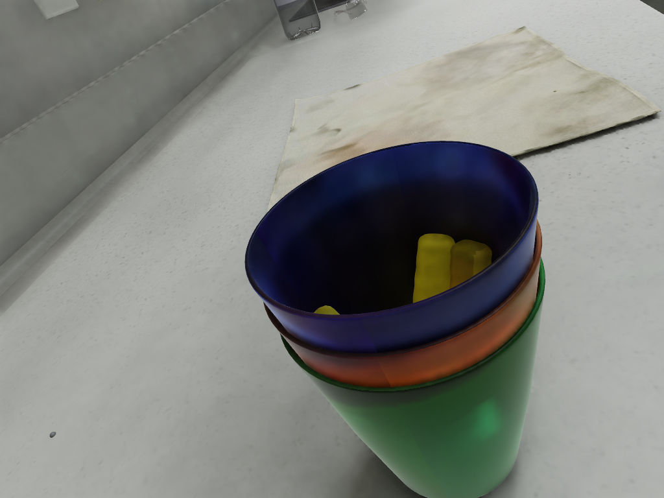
Relative to the camera, the point at [56, 358] sits at a depth of 12.5 in.
A straight line from the point at [304, 113] to the green cup at pixel [478, 426] would be 18.8 in long.
From where the picture was taken, the point at [578, 320] is about 8.3 in away.
The green cup at pixel [478, 426] has a depth from the camera of 5.0 in.
